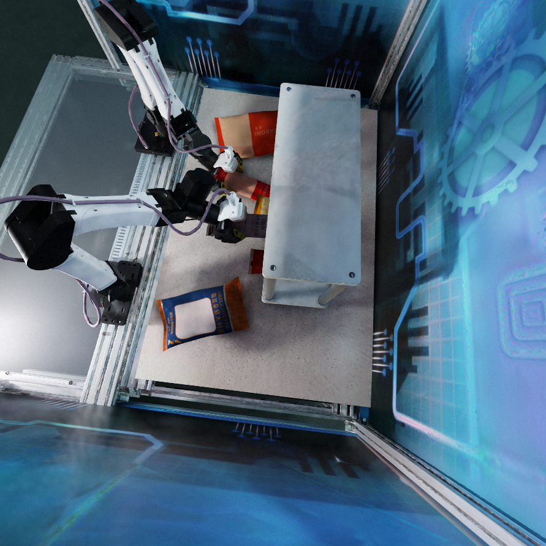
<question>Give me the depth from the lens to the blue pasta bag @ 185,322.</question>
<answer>818 mm</answer>
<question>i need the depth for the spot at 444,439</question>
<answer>494 mm</answer>
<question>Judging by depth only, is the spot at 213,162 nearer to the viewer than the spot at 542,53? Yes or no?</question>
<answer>no</answer>
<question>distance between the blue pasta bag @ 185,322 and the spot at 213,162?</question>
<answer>515 mm</answer>
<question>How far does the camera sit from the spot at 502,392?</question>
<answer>394 mm</answer>
